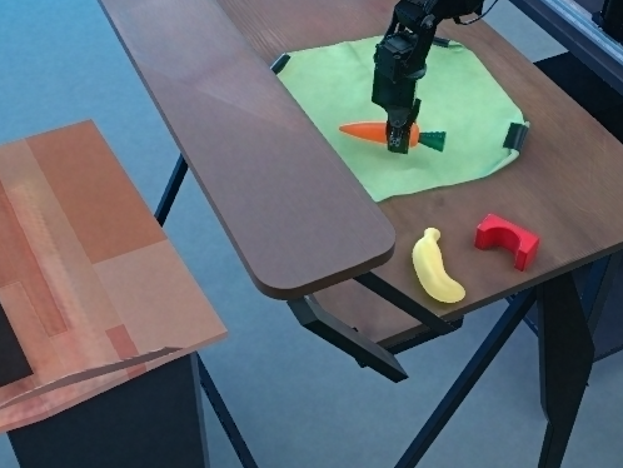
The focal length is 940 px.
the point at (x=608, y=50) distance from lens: 1270 mm
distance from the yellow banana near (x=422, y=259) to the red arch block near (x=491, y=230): 87 mm
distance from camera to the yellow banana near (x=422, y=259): 952 mm
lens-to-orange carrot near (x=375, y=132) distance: 1070 mm
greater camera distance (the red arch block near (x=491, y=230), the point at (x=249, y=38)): the point at (x=249, y=38)
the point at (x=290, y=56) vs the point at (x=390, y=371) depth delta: 333 mm
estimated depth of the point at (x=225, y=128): 934 mm
